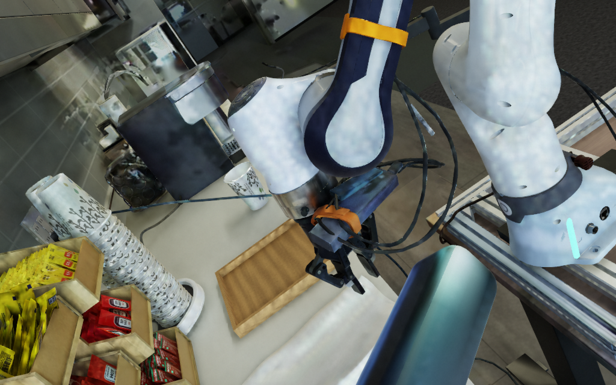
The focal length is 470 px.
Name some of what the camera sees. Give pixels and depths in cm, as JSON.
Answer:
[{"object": "black coffee machine", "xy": [163, 130], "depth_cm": 151.9}, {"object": "wooden tray wall", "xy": [271, 236], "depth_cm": 110.4}]

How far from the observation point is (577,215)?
721mm

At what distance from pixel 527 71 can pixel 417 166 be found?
23.2 cm

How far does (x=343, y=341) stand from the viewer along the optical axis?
0.76m

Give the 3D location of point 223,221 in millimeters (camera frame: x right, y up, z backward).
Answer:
(-240, -83, -1347)

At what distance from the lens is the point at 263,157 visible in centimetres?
59.5

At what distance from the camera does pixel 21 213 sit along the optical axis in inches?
45.88

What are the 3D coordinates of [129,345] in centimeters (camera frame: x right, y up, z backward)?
(-28.4, -24.3, -75.1)

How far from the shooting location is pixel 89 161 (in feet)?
6.21

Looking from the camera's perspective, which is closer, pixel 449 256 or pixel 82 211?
pixel 449 256

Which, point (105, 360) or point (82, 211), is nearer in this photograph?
point (105, 360)

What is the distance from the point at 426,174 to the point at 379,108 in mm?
101

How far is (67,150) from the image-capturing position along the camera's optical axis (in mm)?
1744

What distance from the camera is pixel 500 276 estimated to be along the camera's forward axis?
0.87m

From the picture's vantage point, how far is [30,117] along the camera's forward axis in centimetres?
161.7

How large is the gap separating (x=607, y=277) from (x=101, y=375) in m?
0.77

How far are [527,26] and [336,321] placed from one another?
1.717 feet

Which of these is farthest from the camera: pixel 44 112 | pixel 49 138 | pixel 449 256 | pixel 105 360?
pixel 44 112
